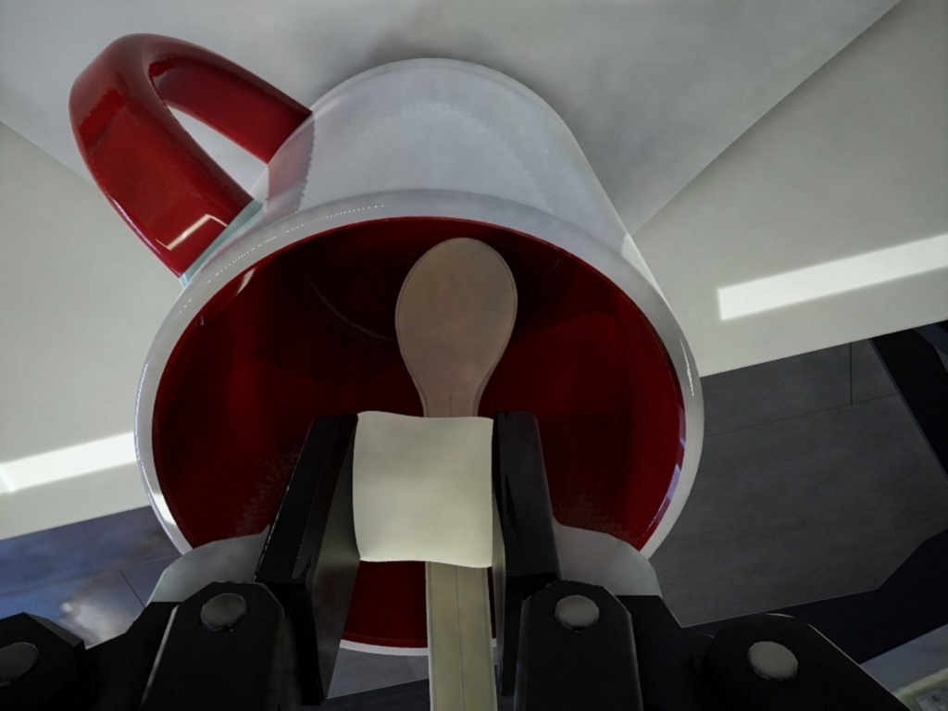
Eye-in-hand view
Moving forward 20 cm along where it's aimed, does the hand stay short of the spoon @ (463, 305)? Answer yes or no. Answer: No
